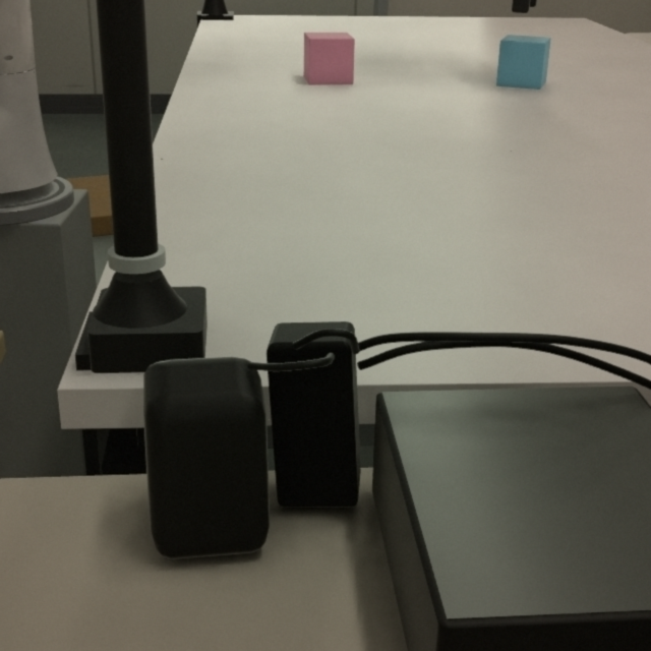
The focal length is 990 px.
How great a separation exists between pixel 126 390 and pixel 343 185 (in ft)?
1.357

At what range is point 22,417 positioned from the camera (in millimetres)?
1342

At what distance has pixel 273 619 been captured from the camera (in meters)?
0.421

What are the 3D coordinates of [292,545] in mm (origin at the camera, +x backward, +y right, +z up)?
(-468, -16, -104)

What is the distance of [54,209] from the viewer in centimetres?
125.4

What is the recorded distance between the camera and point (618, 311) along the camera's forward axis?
0.640 m

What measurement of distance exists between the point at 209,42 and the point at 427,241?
102.6 cm

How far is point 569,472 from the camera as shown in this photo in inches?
16.63

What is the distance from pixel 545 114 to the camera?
3.890ft

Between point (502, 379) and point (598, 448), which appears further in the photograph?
point (502, 379)

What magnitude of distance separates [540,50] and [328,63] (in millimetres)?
282

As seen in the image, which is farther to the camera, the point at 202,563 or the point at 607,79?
the point at 607,79

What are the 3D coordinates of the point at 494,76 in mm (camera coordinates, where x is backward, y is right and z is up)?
(-1410, 242, 355)

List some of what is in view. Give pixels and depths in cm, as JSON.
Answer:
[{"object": "pink cube", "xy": [321, 50], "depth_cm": 130.7}, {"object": "blue cube", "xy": [530, 58], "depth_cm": 131.3}, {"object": "small desk gadget", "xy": [218, 430], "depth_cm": 44.0}]

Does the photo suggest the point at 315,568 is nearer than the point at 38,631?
No

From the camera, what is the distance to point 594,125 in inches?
44.69

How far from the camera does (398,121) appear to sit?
1136mm

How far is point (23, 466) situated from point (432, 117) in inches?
28.88
